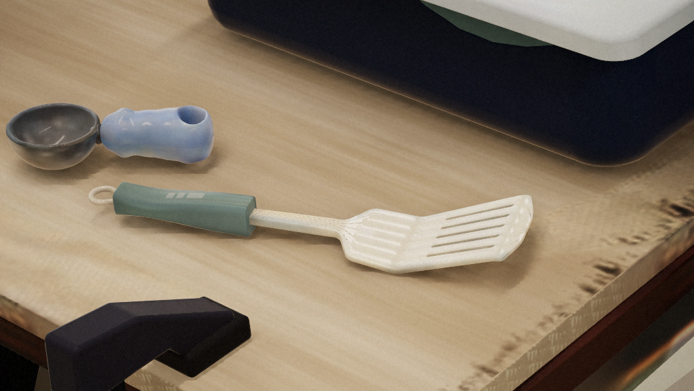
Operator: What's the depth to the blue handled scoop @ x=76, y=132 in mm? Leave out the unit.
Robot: 972
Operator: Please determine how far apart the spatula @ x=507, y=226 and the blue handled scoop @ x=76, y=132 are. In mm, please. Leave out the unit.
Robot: 211
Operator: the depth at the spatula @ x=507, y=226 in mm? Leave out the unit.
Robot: 864
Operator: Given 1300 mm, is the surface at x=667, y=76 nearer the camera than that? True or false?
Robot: true
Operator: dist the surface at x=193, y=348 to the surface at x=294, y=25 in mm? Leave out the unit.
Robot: 219
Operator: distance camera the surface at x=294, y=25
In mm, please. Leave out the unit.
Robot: 999
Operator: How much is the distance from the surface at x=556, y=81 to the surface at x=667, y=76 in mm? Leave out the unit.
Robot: 44
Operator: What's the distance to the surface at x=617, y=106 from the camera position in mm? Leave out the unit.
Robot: 892
